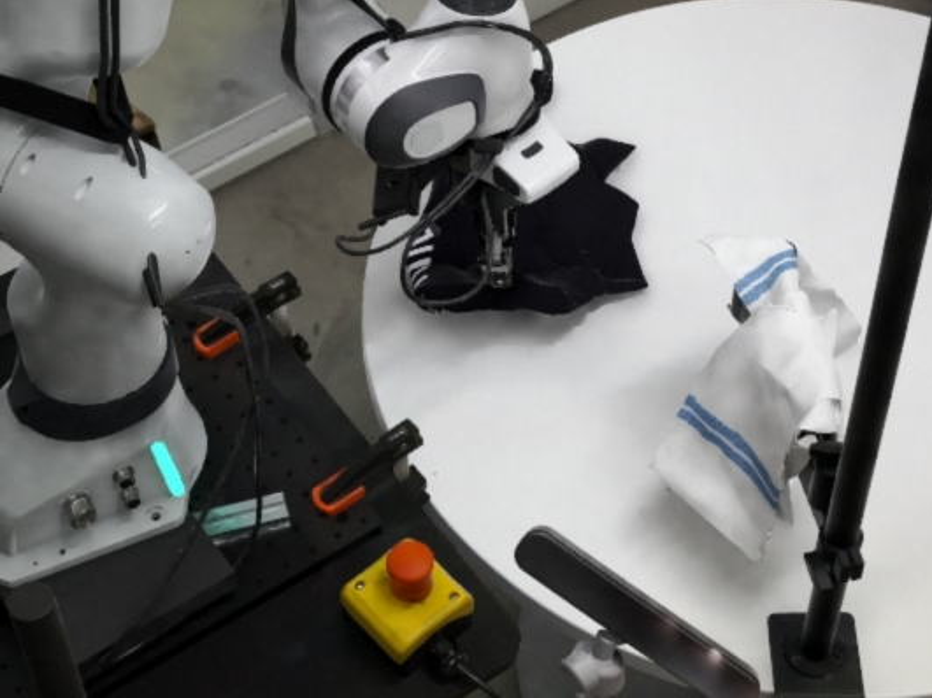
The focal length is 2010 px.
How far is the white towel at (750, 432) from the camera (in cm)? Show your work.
True span ≈ 25.6 cm
Edges: (728, 538), (790, 245)
Span in pixels = √((790 - 728)² + (538 - 245)²) = 299 px
Distance = focal length × true span / span in pixels = 2010 × 25.6 / 299 = 172.1 cm
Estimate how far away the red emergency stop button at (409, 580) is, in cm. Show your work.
True span ≈ 5.0 cm
Edges: (409, 540), (409, 602)
Span in pixels = 602 - 540 = 62 px
Distance = focal length × true span / span in pixels = 2010 × 5.0 / 62 = 162.1 cm
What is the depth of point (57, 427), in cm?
154.6
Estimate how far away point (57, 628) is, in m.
1.211
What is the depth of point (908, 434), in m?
1.910
